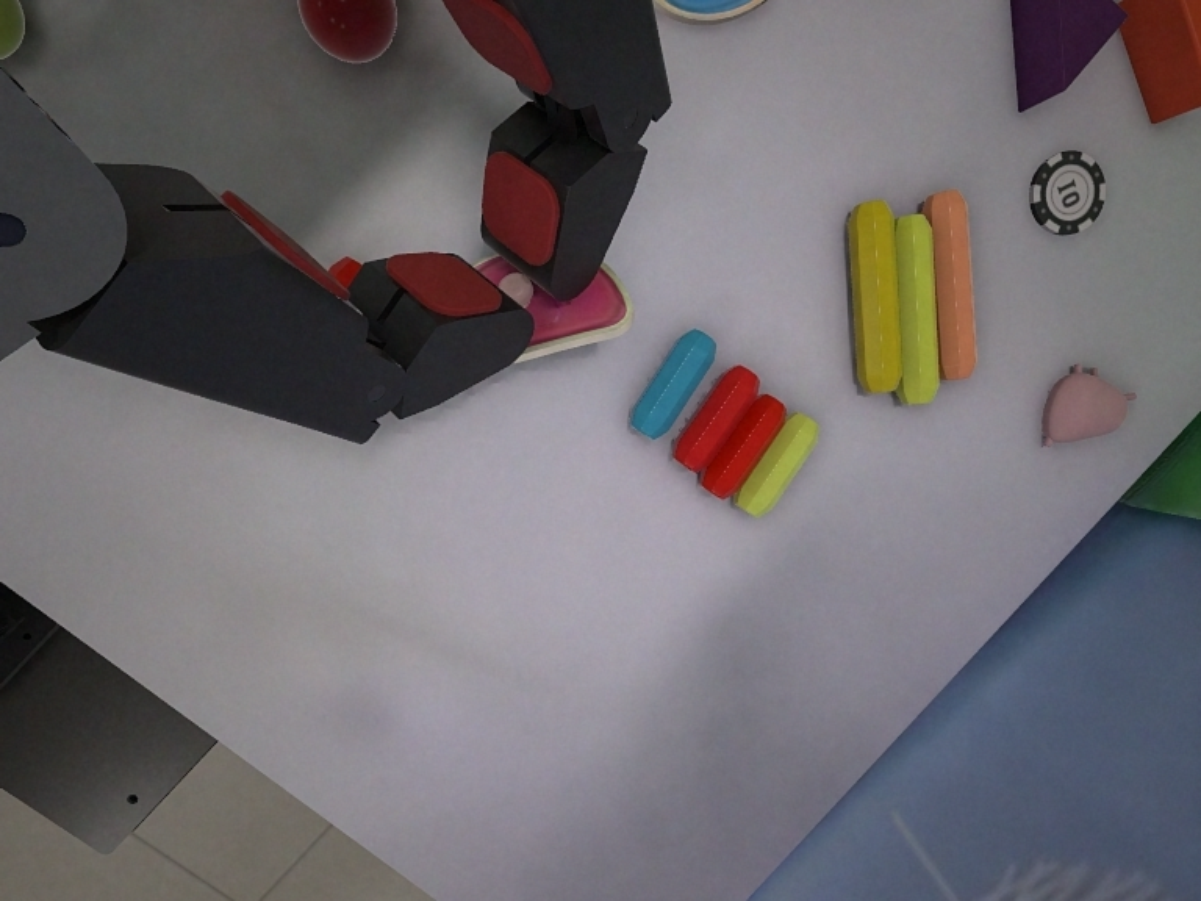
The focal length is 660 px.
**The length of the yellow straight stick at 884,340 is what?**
86 millimeters

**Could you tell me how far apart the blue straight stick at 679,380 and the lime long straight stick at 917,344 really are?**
113 millimeters

